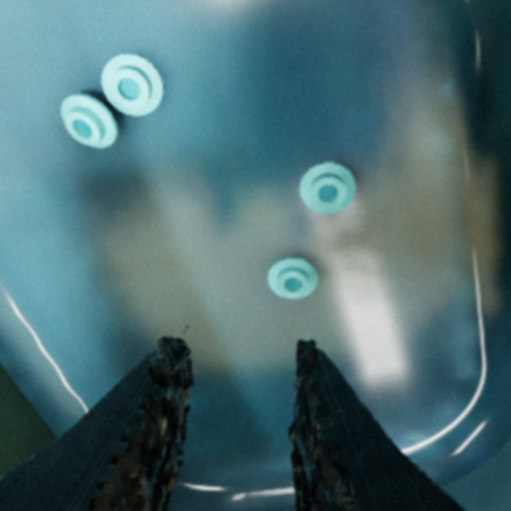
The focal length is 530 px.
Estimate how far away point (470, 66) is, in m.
0.10
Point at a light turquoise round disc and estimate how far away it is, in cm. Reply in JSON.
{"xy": [301, 277], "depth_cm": 12.0}
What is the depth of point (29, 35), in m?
0.10
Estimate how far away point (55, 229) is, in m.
0.12
